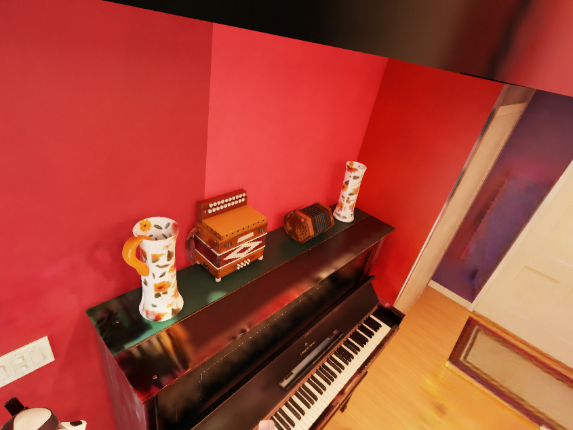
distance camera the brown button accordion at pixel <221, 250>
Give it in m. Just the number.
1.16

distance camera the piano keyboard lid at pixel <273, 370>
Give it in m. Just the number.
1.38

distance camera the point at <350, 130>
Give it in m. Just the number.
1.83

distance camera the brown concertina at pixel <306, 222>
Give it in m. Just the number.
1.50

